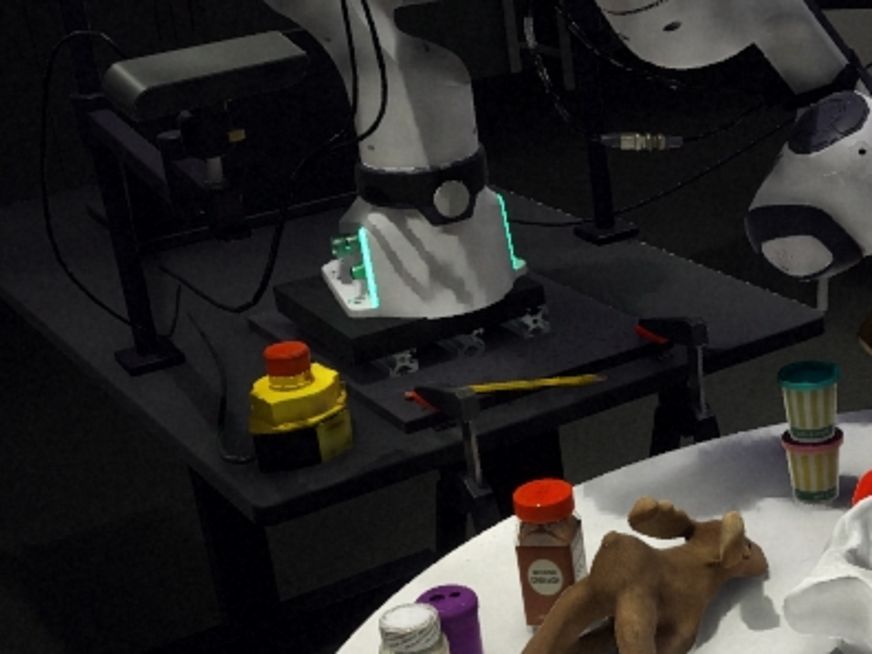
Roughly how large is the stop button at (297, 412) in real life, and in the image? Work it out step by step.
Actual size ≈ 10.8 cm
Edge pixels: (286, 341), (306, 466)
Size in pixels = √((306 − 286)² + (466 − 341)²) = 127 px
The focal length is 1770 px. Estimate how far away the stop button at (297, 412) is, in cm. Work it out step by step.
Depth = focal length × actual size ÷ size in pixels = 1770 × 10.8 ÷ 127 = 150.5 cm
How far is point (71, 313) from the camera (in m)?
1.945
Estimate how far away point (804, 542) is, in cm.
140.9
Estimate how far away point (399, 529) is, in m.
3.089
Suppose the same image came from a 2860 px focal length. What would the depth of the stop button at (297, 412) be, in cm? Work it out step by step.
Depth = focal length × actual size ÷ size in pixels = 2860 × 10.8 ÷ 127 = 243.2 cm
